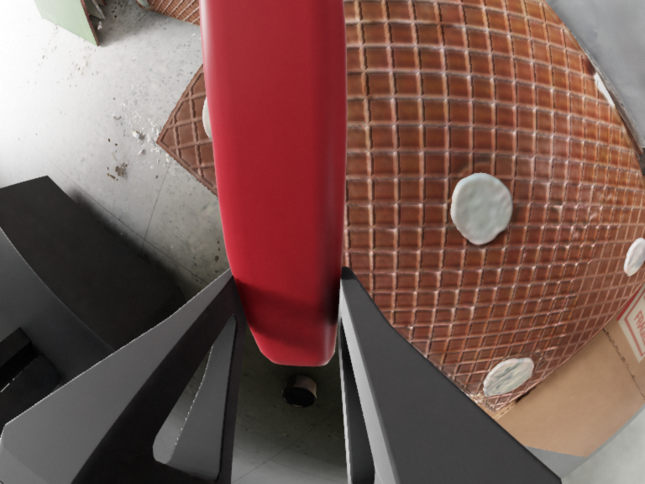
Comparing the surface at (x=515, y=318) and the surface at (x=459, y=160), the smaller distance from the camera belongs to the surface at (x=459, y=160).
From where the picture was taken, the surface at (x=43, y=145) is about 47 centimeters away.
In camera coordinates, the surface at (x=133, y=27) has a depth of 37 centimeters.
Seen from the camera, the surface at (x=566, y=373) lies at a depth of 23 centimeters.
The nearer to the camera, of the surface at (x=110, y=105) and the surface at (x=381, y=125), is the surface at (x=381, y=125).
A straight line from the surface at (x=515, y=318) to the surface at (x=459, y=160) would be 13 centimeters long.
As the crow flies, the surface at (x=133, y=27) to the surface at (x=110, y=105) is 18 centimeters.
